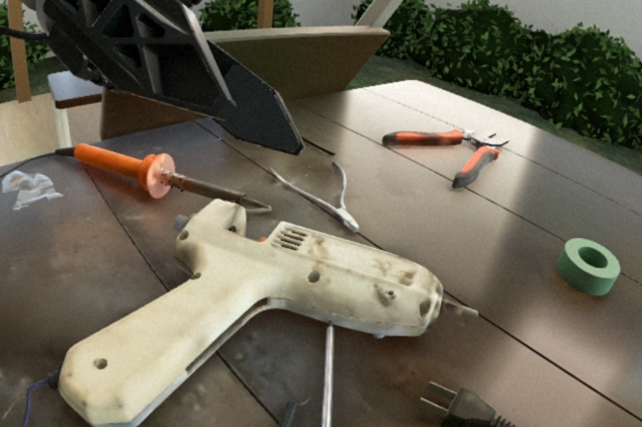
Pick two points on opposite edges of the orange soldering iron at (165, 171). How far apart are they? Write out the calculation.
Physical span ≈ 3.6 cm
Edge pixels: (154, 197), (172, 157)
Span in the image = √((172 - 154)² + (197 - 157)²) = 44 px
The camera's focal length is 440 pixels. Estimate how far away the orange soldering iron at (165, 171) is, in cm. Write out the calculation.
Depth = focal length · physical span / span in the image = 440 · 3.6 / 44 = 36.0 cm
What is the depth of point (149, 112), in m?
0.466
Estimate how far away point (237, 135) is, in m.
0.197
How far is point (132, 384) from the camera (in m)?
0.162
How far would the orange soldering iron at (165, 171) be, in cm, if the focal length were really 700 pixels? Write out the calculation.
Depth = focal length · physical span / span in the image = 700 · 3.6 / 44 = 57.3 cm
